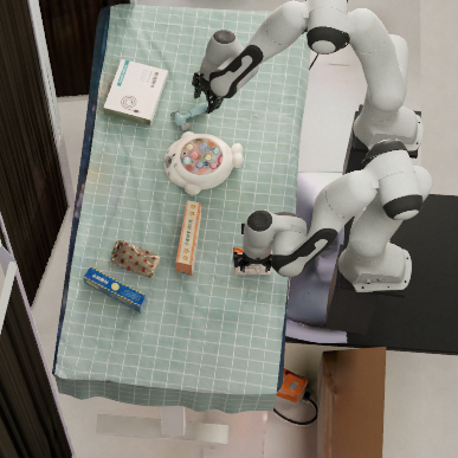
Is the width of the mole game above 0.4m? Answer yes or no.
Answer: no
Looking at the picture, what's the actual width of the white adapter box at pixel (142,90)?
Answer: 0.17m
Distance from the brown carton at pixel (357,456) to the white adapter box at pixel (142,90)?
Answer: 1.43m
